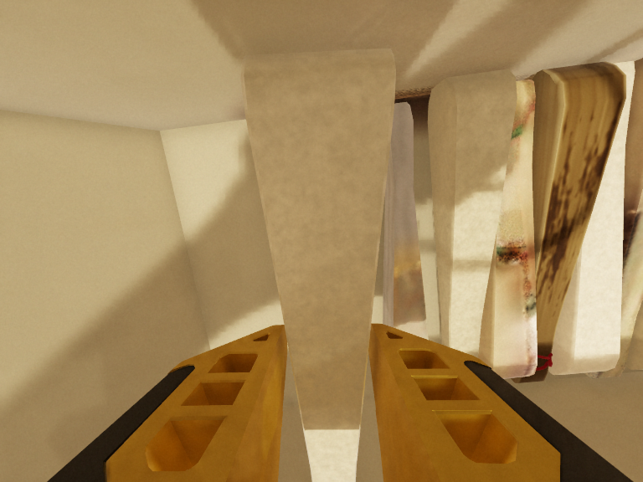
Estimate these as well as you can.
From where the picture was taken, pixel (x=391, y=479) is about 58 mm away.
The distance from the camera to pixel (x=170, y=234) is 135 mm.
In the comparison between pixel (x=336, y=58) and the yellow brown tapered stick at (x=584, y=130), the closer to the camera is pixel (x=336, y=58).
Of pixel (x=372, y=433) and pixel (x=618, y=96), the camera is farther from pixel (x=372, y=433).
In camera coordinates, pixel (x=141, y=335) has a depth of 123 mm.
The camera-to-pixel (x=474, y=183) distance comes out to 111 mm.
